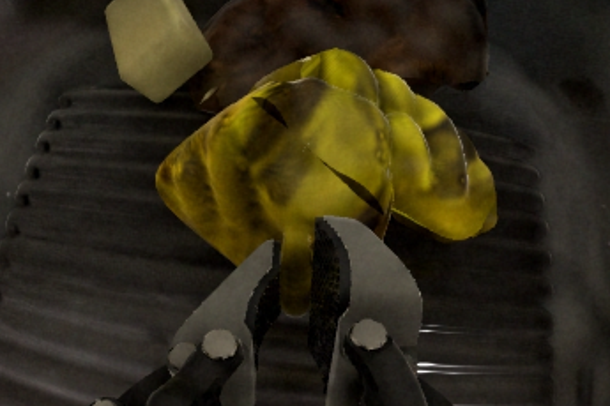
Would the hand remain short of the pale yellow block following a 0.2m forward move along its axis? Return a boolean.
False
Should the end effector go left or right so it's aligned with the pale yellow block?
Left!
